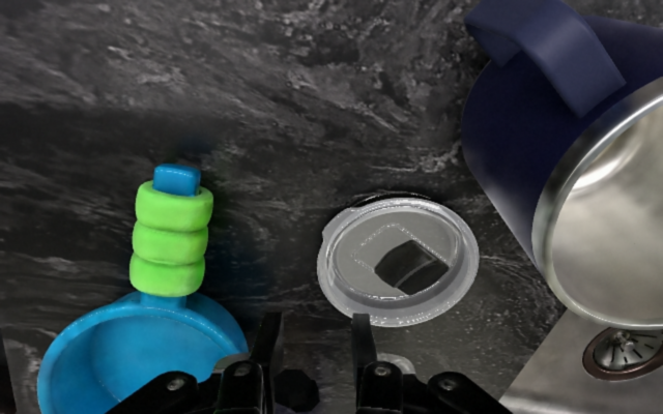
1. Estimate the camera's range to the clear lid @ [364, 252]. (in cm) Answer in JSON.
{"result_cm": 24.1}
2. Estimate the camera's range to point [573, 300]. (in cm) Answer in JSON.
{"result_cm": 13.6}
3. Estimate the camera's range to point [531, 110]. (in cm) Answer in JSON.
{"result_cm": 13.9}
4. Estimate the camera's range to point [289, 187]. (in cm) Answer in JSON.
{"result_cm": 22.8}
